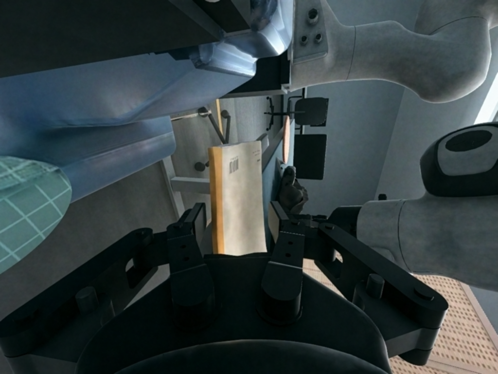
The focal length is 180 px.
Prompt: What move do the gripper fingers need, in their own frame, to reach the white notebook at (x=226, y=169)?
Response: Left 0.8cm, up 3.5cm, forward 0.9cm.

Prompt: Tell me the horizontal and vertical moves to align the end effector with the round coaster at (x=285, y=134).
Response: Right 14.2cm, up 6.2cm.

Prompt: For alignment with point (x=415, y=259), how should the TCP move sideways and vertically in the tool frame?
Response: Right 18.5cm, down 6.3cm.

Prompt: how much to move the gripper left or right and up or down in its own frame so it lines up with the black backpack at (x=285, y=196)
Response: Right 10.6cm, down 7.1cm.

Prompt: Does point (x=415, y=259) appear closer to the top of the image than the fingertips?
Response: No.

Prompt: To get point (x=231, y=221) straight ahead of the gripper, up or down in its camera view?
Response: Down.

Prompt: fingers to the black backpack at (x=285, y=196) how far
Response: 27.2cm.

